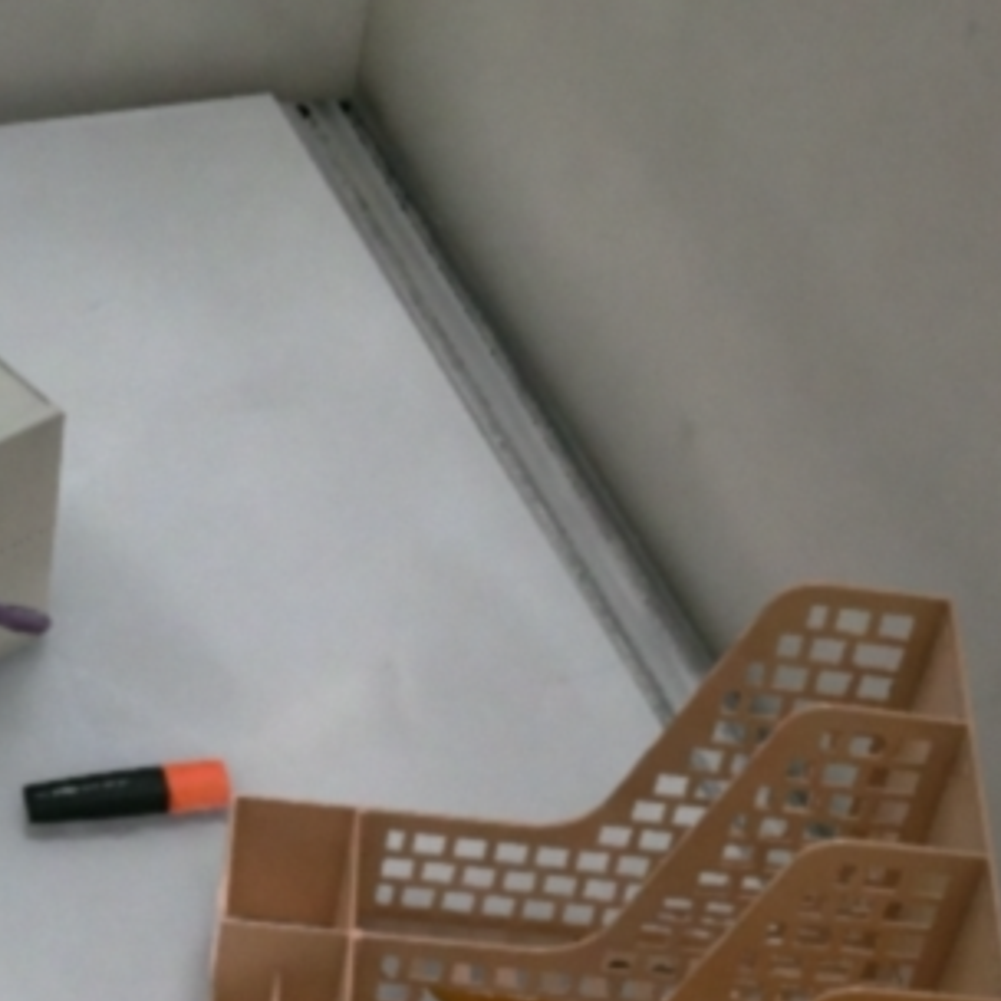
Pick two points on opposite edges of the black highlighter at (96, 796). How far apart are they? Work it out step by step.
Real size: about 7.5 cm
Edge pixels: (23, 805), (167, 789)
Size in the image = sqrt((167 - 23)^2 + (805 - 789)^2) = 145 px
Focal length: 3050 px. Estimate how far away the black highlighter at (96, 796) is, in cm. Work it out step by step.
Distance from the camera = focal length * real size / size in the image = 3050 * 7.5 / 145 = 157.8 cm
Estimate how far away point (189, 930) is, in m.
1.55
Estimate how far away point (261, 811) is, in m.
1.51
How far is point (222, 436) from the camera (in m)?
1.83
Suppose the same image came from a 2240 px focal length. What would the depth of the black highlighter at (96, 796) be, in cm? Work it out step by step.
Distance from the camera = focal length * real size / size in the image = 2240 * 7.5 / 145 = 115.9 cm
